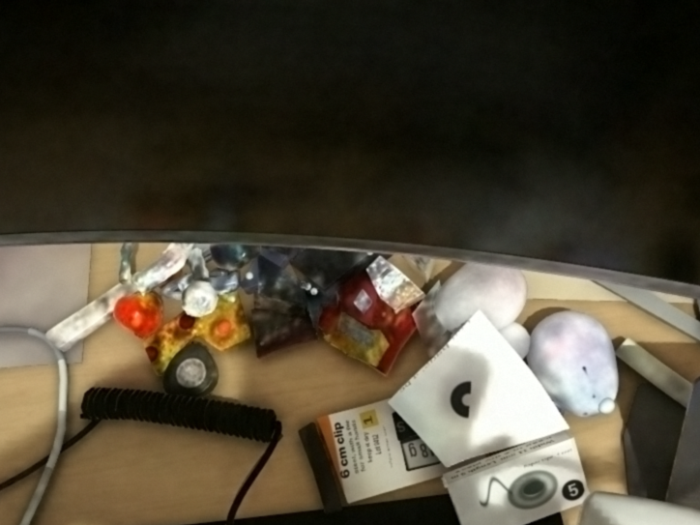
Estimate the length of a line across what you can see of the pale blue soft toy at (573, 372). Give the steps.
True size ≈ 7.4 cm
Edges: (561, 311), (583, 416)
Size in the image = sqrt((583 - 561)^2 + (416 - 311)^2) = 107 px
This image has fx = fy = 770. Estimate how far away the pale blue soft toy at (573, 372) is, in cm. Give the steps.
Distance from the camera = focal length * true size / size in the image = 770 * 7.4 / 107 = 53.3 cm
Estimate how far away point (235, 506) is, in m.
0.528
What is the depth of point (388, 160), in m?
0.409
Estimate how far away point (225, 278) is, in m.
0.600
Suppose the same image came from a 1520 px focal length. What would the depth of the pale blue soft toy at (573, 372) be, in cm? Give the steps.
Distance from the camera = focal length * true size / size in the image = 1520 * 7.4 / 107 = 105.1 cm
